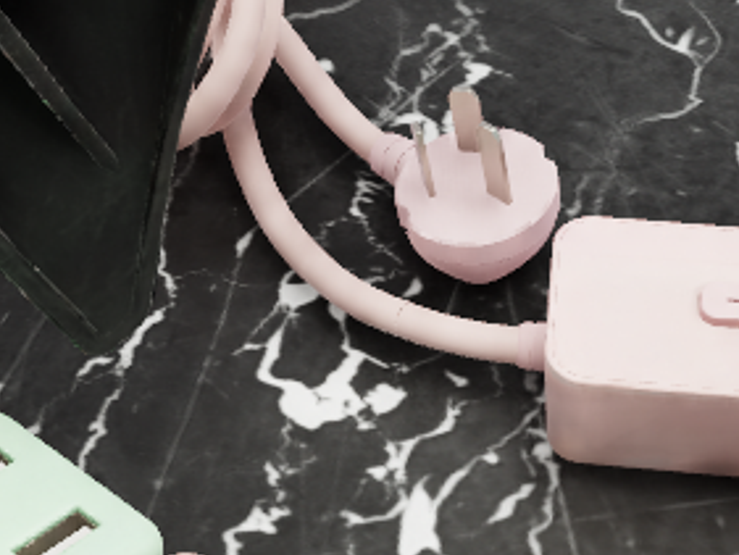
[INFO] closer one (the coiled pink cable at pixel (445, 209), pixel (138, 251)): pixel (138, 251)
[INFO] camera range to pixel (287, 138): 17 inches
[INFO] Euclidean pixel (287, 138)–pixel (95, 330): 5 inches
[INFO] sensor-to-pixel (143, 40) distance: 12 inches
